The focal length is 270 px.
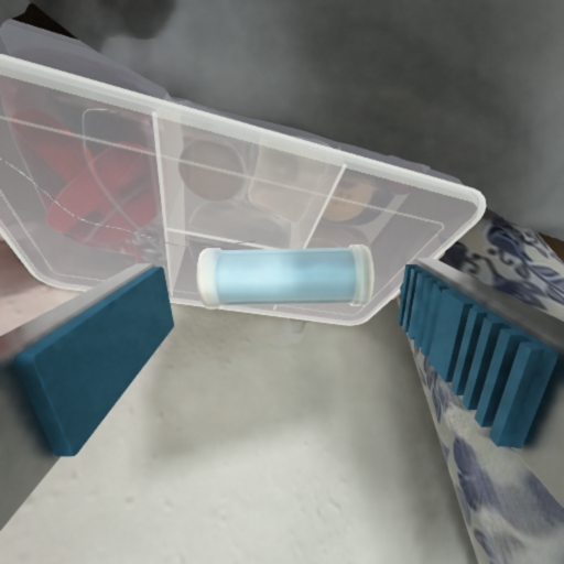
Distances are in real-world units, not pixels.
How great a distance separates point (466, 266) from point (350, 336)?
0.069 metres

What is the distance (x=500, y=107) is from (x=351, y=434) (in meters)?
0.139

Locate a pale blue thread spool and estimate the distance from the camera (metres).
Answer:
(344, 270), 0.091 metres

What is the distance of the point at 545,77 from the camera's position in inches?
3.34

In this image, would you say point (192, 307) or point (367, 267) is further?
point (192, 307)

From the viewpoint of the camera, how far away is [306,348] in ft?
0.478

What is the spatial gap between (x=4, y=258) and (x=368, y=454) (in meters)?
0.196

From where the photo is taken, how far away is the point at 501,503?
0.274 ft

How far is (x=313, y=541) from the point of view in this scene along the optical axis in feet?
0.332

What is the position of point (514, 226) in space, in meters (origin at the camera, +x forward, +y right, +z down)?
(0.123, 0.107, -0.026)

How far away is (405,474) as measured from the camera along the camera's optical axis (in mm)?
123

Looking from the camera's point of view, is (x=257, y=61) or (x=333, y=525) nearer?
(x=257, y=61)

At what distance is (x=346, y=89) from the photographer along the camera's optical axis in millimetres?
75

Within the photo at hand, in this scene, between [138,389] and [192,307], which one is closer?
[138,389]

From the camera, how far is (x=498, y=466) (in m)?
0.086

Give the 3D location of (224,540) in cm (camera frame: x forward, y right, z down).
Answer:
(9.5, -2.0, 9.1)

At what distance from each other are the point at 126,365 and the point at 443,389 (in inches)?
4.57

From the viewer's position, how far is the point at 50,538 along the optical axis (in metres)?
0.084
